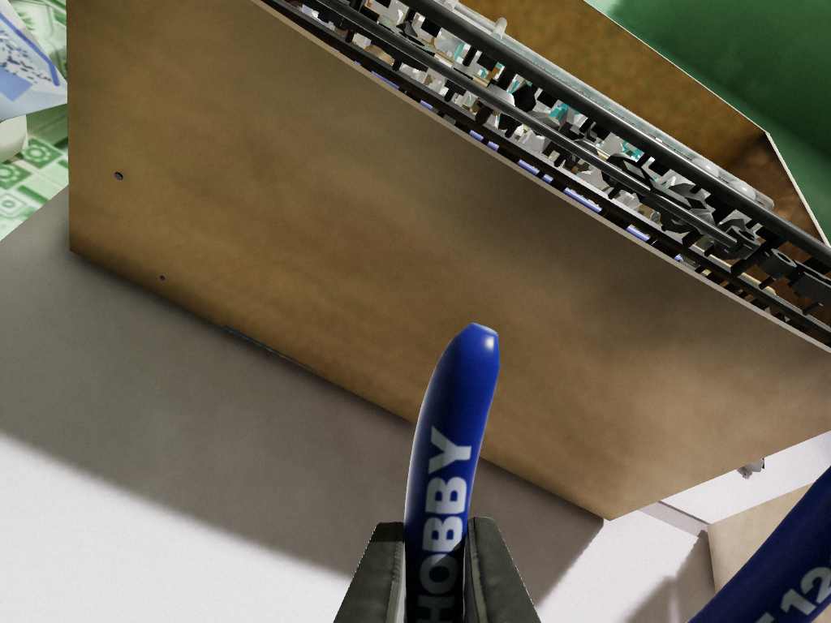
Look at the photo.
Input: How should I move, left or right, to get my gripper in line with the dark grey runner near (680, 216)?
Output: right
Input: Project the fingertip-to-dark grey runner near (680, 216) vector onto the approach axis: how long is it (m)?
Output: 0.089
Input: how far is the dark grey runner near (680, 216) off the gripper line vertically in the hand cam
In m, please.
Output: 0.026 up
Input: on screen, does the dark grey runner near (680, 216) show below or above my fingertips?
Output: above
